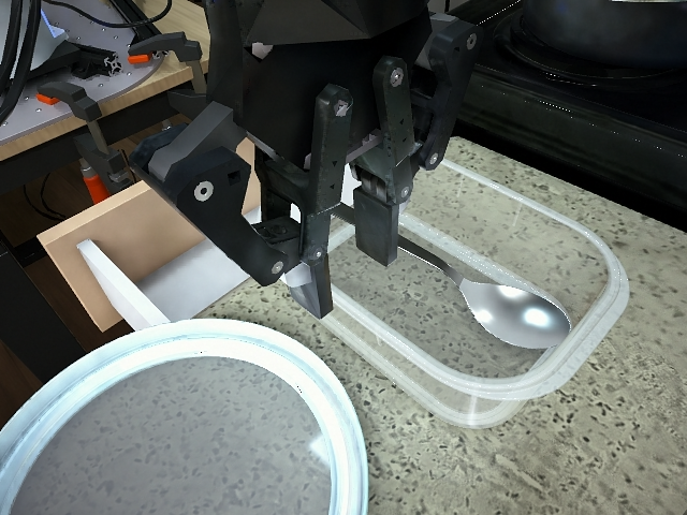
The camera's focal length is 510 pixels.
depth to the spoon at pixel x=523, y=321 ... 29.9 cm
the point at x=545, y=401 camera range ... 26.8 cm
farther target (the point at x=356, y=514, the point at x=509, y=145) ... the point at x=509, y=145
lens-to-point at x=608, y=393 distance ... 27.0 cm
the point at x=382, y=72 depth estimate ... 15.9 cm
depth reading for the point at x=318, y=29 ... 12.5 cm
